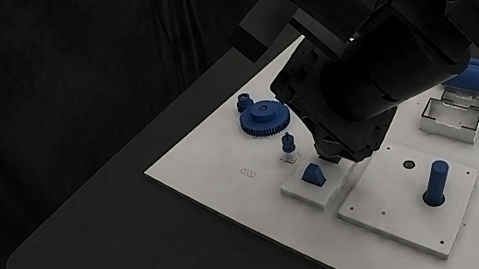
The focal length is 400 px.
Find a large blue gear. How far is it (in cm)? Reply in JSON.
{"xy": [248, 123], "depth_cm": 48.4}
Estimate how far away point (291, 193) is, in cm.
38.1
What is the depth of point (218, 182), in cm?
42.9
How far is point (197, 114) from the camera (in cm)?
55.5
